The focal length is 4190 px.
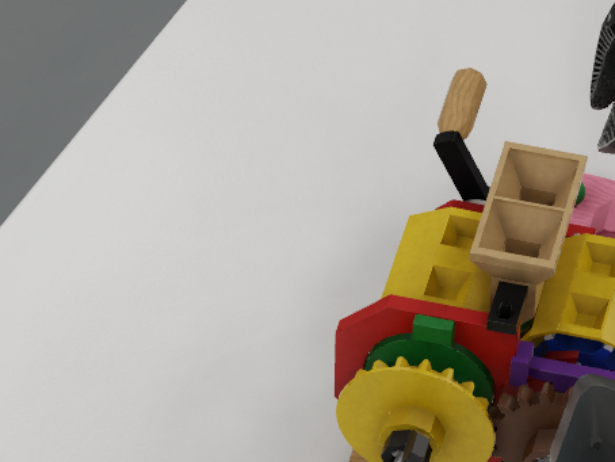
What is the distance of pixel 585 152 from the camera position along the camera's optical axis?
263.7cm

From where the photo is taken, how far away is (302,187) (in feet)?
8.575

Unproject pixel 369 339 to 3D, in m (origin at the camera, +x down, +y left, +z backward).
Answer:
(0.059, -0.033, -2.272)

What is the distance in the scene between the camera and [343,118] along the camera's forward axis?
8.718ft

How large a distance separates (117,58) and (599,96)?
1.346m

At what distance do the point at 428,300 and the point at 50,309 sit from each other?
0.345 meters

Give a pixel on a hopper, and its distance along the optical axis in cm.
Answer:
[534,229], 225.9 cm

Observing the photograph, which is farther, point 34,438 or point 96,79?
point 96,79

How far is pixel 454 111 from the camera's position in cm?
235.2

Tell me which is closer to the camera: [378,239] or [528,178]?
[528,178]

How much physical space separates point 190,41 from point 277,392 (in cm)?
31.0

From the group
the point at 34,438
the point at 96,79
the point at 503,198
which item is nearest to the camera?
the point at 503,198

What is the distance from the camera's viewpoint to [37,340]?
2.521m

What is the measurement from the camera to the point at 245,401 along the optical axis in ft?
8.162

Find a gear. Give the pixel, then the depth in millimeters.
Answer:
(438, 404), 2244 millimeters

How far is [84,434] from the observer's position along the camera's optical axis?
97.20 inches

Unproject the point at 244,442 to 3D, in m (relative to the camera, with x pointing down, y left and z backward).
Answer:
(0.124, 0.037, -2.465)

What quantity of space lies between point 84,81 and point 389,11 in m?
1.131

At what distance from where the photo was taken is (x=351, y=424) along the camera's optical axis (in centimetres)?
227.3

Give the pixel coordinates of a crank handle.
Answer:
(455,109)
